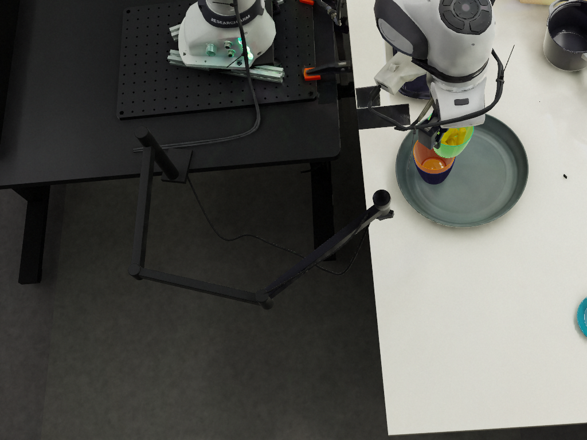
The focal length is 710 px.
Query: Need the closer of the spot at column 541, row 326 and the spot at column 236, row 99 to the camera. Format: JSON
Result: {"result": "spot at column 541, row 326"}
Query: What's the z-distance of the spot at column 243, row 44 from the camera? Report lengths in feet. Format: JSON
Result: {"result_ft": 4.8}
Query: What's the depth to the spot at column 269, row 228? Report lengths in feet. Format: JSON
Result: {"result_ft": 7.4}
Query: How far off is the spot at column 401, row 436 from whoever took this picture? Report lengths in feet. Format: JSON
Result: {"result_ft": 6.5}
